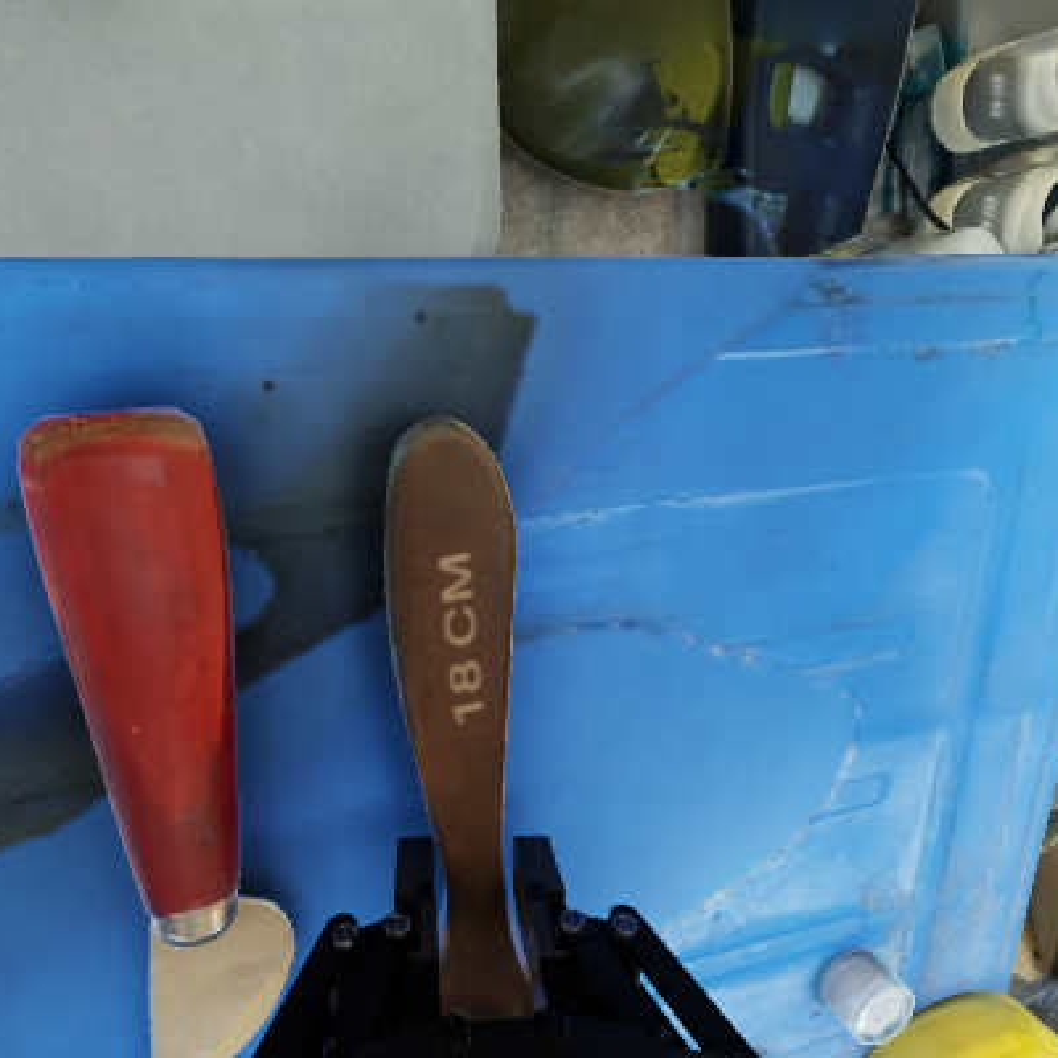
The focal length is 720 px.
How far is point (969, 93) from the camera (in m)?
0.664
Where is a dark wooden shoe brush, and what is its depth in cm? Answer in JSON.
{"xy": [461, 591], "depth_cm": 13.9}
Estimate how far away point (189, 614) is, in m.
0.125
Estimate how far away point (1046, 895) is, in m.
0.566
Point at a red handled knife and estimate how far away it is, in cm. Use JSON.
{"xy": [146, 488], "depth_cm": 11.6}
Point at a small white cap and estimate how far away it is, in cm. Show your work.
Pixel: (874, 1009)
Opposite edges: (835, 965), (898, 1028)
Size in the image = √((898 - 835)² + (1028 - 965)²) = 89 px
Actual size ≈ 2.8 cm
Distance = focal length × actual size / size in the image = 720 × 2.8 / 89 = 22.7 cm
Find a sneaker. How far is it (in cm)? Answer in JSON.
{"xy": [1054, 85], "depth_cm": 60.9}
